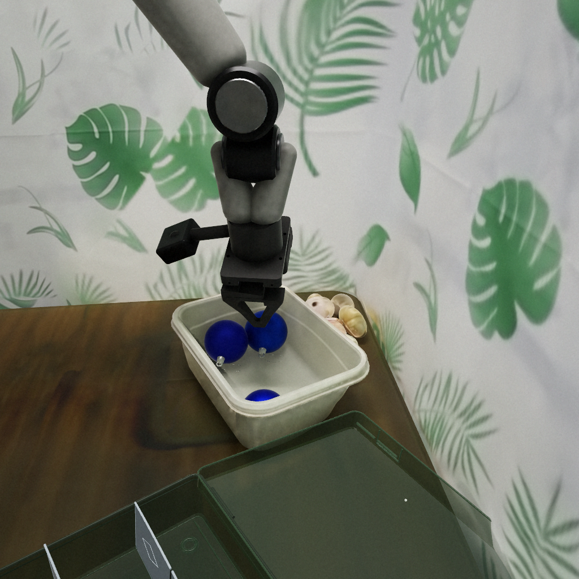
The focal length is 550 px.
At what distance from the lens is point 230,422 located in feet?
1.911

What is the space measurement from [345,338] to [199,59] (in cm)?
32.5

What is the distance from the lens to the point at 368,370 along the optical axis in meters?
0.589

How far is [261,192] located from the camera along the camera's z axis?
0.546 meters

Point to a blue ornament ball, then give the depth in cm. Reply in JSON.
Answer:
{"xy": [221, 346], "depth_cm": 66.6}

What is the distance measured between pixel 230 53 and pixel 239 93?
0.034m

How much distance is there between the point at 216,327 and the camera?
675mm

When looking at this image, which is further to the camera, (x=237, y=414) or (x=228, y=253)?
(x=228, y=253)

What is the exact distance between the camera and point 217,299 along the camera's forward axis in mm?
708

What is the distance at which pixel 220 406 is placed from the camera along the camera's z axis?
0.603 m

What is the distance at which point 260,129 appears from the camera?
19.28 inches

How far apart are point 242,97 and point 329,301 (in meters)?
0.350

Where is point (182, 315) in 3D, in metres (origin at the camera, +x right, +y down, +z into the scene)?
(-0.133, 0.032, 0.685)

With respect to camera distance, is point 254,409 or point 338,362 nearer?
point 254,409

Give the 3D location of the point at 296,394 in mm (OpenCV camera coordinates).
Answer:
(6, 102, 539)

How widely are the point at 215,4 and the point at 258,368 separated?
408mm

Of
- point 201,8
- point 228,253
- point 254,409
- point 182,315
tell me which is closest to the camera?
point 201,8

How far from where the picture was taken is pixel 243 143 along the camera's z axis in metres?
0.526

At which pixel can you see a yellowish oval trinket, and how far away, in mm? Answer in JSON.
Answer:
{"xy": [352, 315], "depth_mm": 741}
